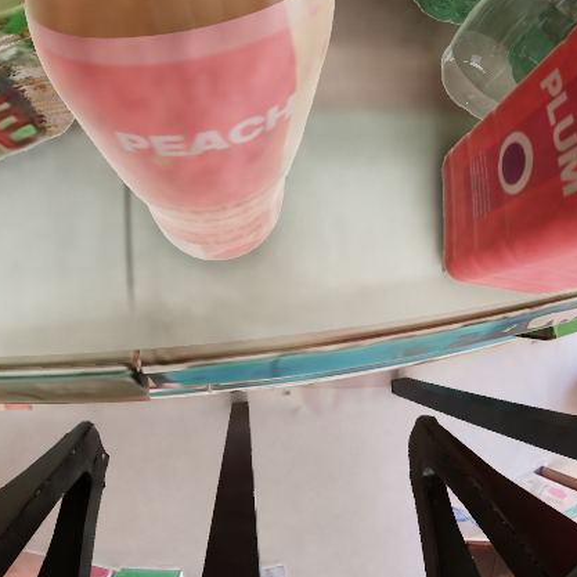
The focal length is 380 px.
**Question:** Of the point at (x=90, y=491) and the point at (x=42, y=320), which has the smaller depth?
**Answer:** The closer one is the point at (x=90, y=491).

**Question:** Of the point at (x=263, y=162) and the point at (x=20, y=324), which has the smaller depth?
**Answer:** The closer one is the point at (x=263, y=162).

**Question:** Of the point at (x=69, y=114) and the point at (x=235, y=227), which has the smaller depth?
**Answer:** The closer one is the point at (x=235, y=227).

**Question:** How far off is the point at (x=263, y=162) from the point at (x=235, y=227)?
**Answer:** Estimated: 53 millimeters.

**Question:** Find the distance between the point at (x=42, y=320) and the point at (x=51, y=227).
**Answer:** About 54 millimeters apart.

